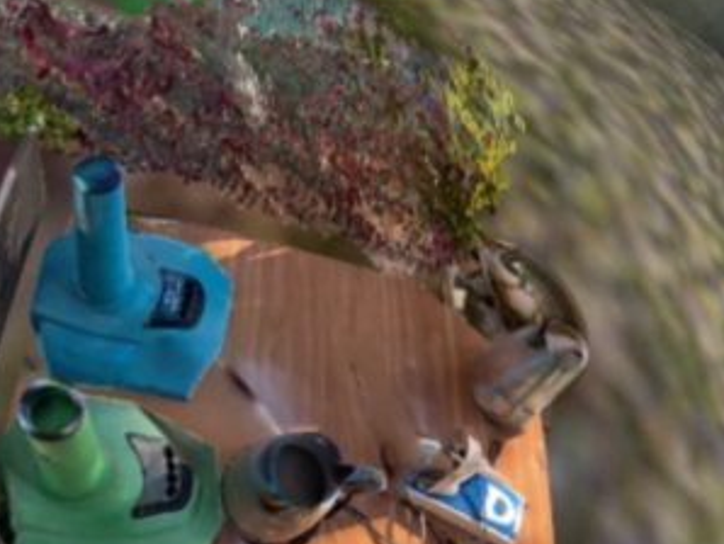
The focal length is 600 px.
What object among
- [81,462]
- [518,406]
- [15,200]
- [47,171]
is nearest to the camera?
[81,462]

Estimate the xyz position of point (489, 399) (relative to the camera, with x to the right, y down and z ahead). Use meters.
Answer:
(0.272, 0.258, 1.218)

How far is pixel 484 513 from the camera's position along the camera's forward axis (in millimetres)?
1043

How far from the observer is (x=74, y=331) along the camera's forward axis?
0.913 metres

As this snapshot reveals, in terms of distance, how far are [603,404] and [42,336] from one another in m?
2.051

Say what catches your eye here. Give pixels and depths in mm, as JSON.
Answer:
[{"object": "steel kettle", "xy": [280, 506], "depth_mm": 771}]

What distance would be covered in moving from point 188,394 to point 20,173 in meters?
0.483

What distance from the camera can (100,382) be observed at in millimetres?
903

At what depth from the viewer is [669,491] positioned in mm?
2143

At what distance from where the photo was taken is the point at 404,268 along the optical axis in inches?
82.38

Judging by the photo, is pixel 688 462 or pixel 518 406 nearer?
pixel 518 406

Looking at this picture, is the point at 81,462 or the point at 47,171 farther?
the point at 47,171

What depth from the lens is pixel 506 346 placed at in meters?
1.198

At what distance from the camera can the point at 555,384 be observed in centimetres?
108.6

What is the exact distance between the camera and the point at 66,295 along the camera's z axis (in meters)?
0.941

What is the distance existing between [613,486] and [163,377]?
1787 mm

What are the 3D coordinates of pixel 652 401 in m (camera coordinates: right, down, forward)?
(1.291, 0.502, 2.379)

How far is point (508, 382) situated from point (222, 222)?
1.017 m
